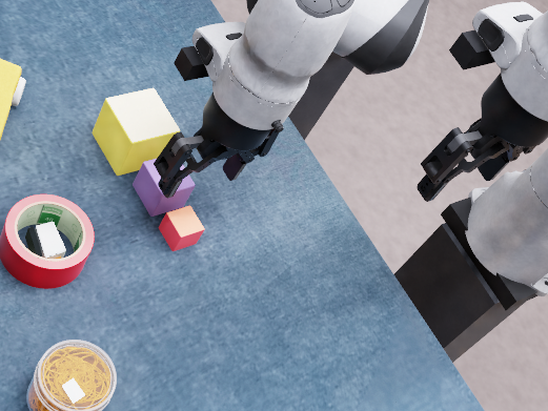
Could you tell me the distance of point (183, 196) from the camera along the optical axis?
1.26 metres

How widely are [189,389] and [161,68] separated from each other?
1.600 feet

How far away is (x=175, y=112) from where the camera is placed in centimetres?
137.4

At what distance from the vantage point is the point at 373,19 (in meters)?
1.01

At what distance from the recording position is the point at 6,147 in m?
1.23

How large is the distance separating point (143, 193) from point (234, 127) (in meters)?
0.25

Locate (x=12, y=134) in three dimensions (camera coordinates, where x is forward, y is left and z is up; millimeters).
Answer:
(1249, 326, 89)

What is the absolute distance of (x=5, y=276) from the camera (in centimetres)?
113.4

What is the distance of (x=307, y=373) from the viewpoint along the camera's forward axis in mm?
1219

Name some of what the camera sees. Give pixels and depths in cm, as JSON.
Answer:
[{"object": "red tape roll", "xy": [64, 216], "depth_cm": 117.3}, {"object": "cube", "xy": [177, 237], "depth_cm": 122.3}]

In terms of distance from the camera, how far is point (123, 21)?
4.704 ft

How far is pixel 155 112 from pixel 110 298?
0.25 meters

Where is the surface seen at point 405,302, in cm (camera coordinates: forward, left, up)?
(134.5, -17.8, -13.1)

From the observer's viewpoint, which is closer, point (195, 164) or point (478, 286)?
point (195, 164)

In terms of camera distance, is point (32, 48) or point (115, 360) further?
point (32, 48)

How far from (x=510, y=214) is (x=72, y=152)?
1.947 feet

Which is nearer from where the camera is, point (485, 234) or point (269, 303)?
point (269, 303)

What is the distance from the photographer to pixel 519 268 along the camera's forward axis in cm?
139.6
